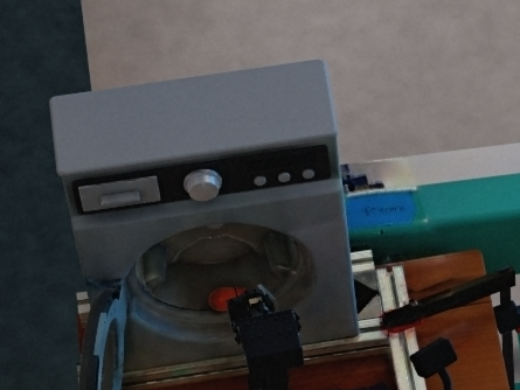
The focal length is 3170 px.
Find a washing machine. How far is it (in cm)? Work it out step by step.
Location: (247, 147)
Edge pixels: (82, 274), (349, 245)
Size in pixels = sqrt((349 - 82)^2 + (274 - 245)^2) = 269 px
Real size ≈ 35.9 cm
Distance from the camera = focal length * real size / size in pixels = 3170 * 35.9 / 269 = 423.1 cm
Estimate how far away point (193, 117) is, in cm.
414.9
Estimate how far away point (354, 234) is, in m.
4.577
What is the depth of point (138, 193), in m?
4.141
